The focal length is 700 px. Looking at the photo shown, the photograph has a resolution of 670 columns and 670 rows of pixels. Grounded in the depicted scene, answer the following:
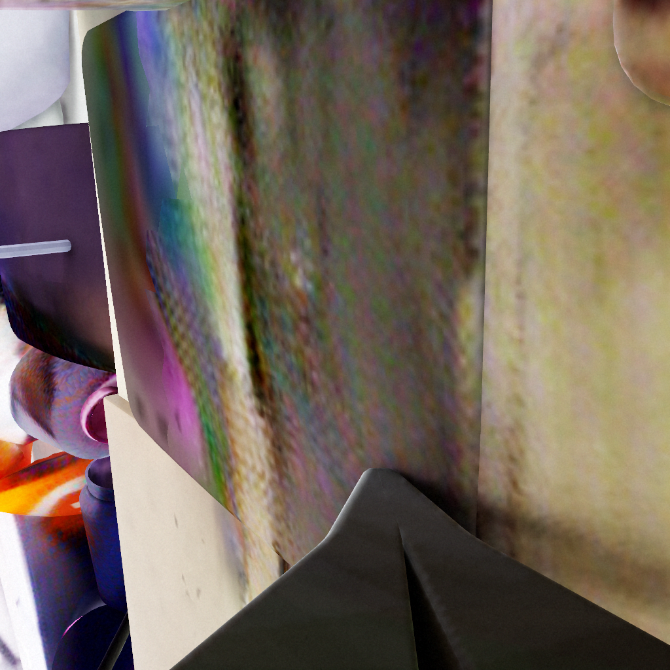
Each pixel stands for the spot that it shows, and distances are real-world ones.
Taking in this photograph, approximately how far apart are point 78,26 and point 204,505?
0.415 ft

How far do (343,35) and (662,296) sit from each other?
0.172 feet

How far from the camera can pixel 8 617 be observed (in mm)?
732

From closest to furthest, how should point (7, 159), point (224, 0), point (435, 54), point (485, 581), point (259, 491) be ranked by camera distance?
point (485, 581)
point (435, 54)
point (224, 0)
point (259, 491)
point (7, 159)

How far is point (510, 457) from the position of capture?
0.083 meters

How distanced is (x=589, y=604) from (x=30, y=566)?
63.3cm

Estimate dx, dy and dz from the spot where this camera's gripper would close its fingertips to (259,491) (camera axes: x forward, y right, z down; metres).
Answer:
(0.029, -0.021, 0.005)

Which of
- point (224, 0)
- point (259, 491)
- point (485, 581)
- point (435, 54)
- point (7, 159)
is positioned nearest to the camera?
point (485, 581)

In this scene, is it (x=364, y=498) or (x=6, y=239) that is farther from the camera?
(x=6, y=239)

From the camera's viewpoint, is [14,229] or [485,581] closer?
[485,581]

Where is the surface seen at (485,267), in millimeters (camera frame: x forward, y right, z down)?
(81, 17, -8)

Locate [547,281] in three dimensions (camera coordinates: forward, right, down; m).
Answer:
(0.075, 0.023, -0.006)

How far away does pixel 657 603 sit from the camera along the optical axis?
0.071 meters

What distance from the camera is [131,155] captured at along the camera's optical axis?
0.154 m

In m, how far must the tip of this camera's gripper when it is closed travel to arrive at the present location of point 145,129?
0.091

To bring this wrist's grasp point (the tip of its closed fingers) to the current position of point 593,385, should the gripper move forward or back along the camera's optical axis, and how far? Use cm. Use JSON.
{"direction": "back", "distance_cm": 3.3}

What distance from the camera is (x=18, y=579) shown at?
604 mm

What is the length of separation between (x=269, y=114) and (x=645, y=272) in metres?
0.062

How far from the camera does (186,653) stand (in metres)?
0.188

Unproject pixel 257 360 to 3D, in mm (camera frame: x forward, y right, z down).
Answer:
(124, -14, 4)

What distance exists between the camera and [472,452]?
0.088 m

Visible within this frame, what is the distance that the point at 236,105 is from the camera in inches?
4.44

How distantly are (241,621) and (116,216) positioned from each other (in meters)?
0.136

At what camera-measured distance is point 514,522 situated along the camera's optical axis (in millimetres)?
85

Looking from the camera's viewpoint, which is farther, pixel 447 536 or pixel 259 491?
pixel 259 491

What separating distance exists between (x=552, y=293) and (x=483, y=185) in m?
0.015

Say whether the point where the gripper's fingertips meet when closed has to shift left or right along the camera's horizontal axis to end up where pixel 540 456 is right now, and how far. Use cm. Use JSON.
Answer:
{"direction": "right", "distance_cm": 1.7}
